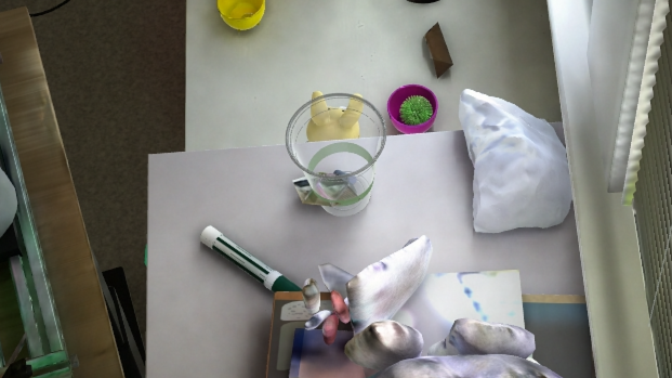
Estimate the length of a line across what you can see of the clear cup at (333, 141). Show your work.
Physical span ≈ 10.4 cm
Endpoints: (318, 197), (347, 93)
Span in the image = √((347 − 318)² + (197 − 93)²) = 108 px
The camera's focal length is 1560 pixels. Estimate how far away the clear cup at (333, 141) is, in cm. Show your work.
Depth = focal length × physical span / span in the image = 1560 × 10.4 / 108 = 150.2 cm
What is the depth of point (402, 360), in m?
1.272
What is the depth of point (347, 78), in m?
1.859
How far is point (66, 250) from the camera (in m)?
1.864
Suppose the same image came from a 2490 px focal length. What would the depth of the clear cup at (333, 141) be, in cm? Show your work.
Depth = focal length × physical span / span in the image = 2490 × 10.4 / 108 = 239.8 cm
